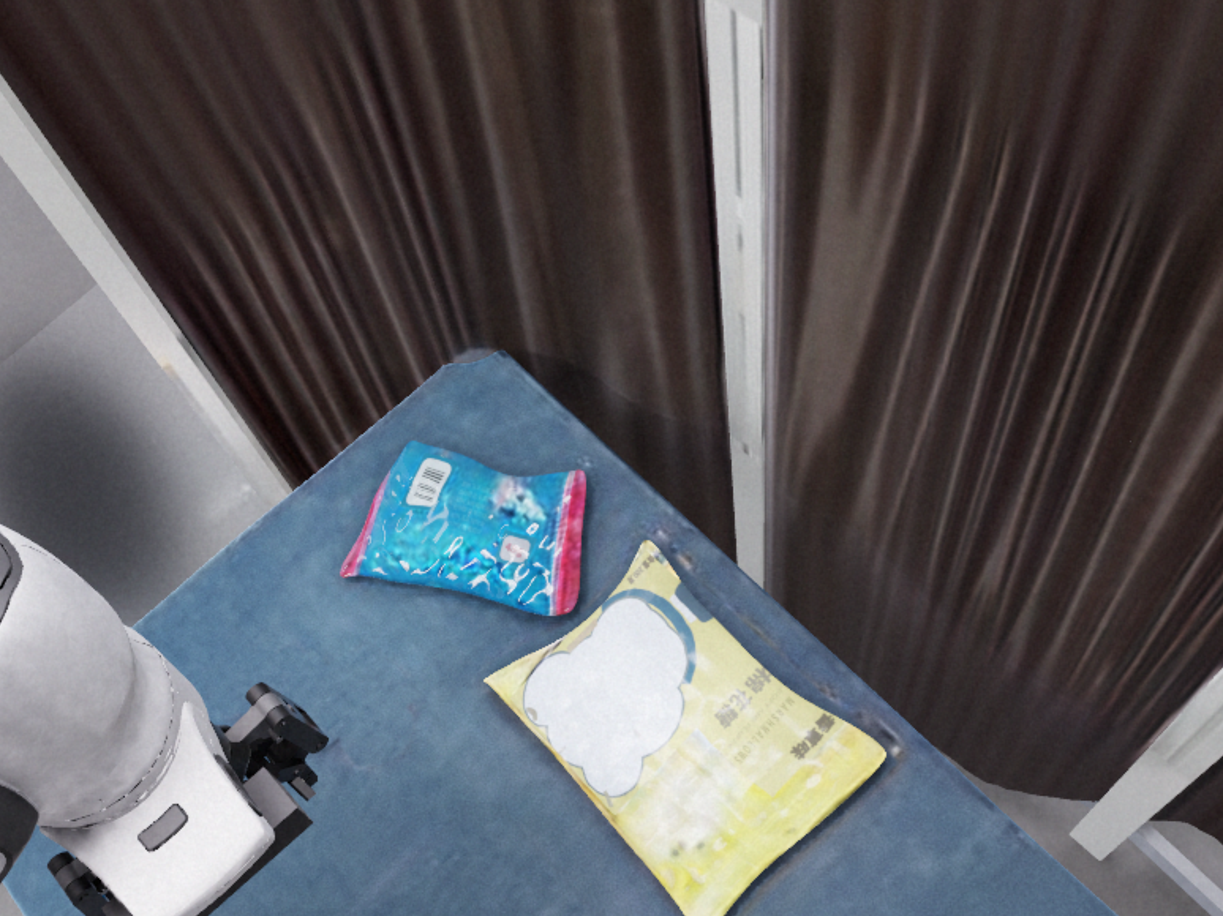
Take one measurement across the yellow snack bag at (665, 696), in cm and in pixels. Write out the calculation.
True span ≈ 22.6 cm
Edges: (593, 613), (794, 844)
Span in pixels = sqrt((794 - 593)^2 + (844 - 613)^2) = 306 px
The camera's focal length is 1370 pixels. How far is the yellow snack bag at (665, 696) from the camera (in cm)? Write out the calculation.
Depth = focal length * true span / span in pixels = 1370 * 22.6 / 306 = 101.2 cm
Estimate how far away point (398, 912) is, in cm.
101.6
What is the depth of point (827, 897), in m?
0.96
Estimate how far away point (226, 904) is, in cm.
104.6
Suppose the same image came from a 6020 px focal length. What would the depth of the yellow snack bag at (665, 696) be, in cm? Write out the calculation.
Depth = focal length * true span / span in pixels = 6020 * 22.6 / 306 = 444.6 cm
